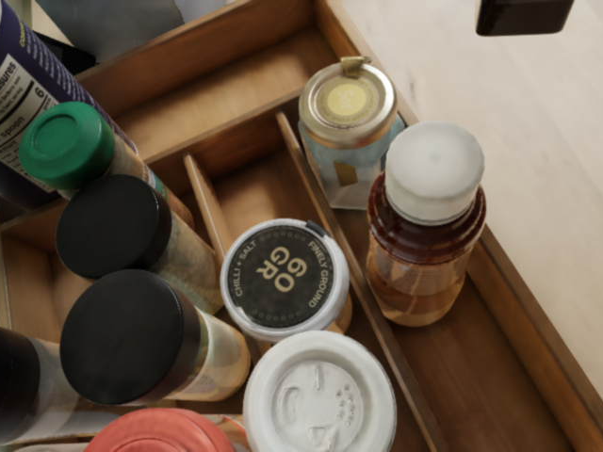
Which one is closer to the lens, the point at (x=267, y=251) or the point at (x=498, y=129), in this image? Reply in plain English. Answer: That would be the point at (x=267, y=251).
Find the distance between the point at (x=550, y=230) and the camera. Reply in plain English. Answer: The camera is 27.5 cm from the point at (x=550, y=230).
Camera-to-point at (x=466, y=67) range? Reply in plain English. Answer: It's about 32.9 cm away.
